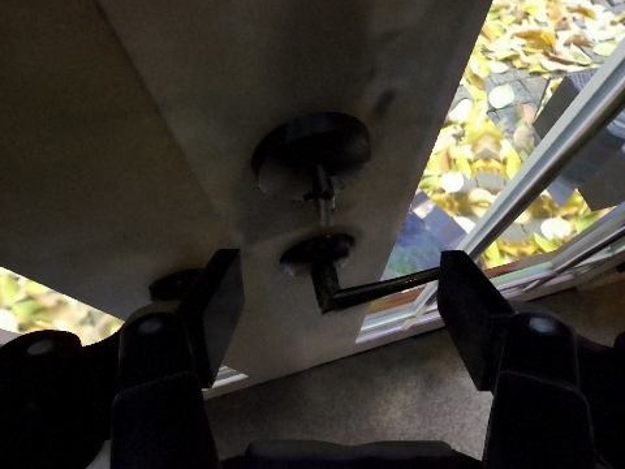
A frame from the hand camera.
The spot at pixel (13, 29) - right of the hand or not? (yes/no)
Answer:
No
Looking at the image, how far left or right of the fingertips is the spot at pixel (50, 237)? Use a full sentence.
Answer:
To line the gripper up with the spot at pixel (50, 237), it needs to move 16 cm left.
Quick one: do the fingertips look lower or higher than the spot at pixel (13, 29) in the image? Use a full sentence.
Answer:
In the image, the fingertips appear lower than the spot at pixel (13, 29).
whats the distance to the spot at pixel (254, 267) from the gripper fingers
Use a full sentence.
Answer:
The spot at pixel (254, 267) sits 21 cm from the gripper's fingertips.
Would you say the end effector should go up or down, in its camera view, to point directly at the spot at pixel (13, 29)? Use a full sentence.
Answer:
In my own camera frame, to point at the spot at pixel (13, 29) I have to go up.
